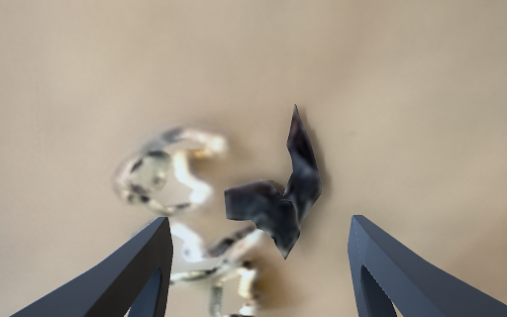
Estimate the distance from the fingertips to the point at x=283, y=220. 2.5 cm
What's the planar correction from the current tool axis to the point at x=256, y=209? 0.1 cm to the left, 1.0 cm down
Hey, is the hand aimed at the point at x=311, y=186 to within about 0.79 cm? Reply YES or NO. NO
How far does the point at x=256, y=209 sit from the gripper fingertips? 2.6 cm
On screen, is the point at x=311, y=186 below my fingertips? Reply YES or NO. NO
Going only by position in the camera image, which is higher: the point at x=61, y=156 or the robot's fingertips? the point at x=61, y=156
